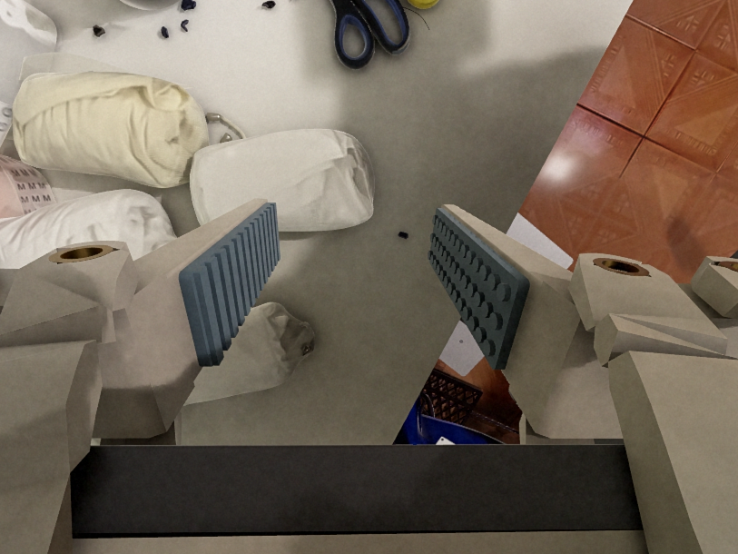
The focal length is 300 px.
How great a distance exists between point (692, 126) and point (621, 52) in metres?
0.38

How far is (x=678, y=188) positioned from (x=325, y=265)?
148.0 centimetres

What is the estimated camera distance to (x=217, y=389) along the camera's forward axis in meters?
0.33

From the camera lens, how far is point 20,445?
0.01 metres

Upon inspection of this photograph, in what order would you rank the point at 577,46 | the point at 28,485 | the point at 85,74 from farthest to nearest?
1. the point at 577,46
2. the point at 85,74
3. the point at 28,485

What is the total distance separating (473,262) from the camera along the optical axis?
66 millimetres

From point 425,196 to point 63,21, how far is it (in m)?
0.43

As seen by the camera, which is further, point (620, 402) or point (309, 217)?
point (309, 217)

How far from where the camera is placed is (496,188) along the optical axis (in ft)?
1.12

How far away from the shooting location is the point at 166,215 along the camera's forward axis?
1.115 ft

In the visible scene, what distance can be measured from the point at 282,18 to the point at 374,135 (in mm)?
149

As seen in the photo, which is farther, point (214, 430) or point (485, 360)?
point (485, 360)

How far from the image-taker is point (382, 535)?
0.02m

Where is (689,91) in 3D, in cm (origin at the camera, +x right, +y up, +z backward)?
(112.7, 65.9, -109.4)

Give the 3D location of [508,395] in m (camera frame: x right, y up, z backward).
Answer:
(0.601, -0.509, -1.342)

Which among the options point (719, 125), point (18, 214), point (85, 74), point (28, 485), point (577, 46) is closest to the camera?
point (28, 485)

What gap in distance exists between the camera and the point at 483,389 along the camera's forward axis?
1338 millimetres

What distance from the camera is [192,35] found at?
31.4 centimetres

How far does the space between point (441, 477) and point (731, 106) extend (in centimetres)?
178.3

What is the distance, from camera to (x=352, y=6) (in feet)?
0.98

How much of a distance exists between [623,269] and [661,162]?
5.155 feet

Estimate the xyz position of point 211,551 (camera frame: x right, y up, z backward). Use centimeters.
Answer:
(-0.8, -1.4, -1.5)

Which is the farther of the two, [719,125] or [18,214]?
[719,125]
